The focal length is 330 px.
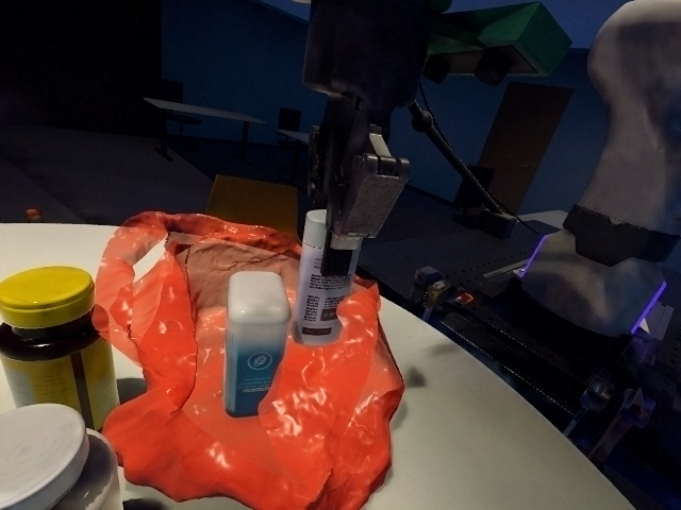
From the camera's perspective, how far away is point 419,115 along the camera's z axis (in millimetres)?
731

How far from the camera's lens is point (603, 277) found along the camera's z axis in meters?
0.41

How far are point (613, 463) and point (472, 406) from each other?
0.487 feet

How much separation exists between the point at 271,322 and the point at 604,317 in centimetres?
43.9

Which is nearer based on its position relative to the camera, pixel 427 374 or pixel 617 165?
pixel 427 374

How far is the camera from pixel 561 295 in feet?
1.45

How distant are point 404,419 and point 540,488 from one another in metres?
0.10

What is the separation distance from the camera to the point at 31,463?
110 mm

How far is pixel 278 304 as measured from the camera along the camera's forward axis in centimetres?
21.2

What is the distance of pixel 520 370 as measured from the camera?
37.5 centimetres

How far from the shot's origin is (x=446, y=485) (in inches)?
8.98

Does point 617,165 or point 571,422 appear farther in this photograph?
point 617,165

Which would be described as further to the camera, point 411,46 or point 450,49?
point 450,49

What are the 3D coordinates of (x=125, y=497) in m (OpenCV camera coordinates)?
(-0.122, 0.138, 0.187)

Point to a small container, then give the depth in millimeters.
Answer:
(253, 311), 202 millimeters

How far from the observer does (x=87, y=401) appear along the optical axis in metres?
0.20

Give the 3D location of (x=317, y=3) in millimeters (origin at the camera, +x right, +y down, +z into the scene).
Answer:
(-13, -139, 181)

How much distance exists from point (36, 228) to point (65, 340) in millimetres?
373
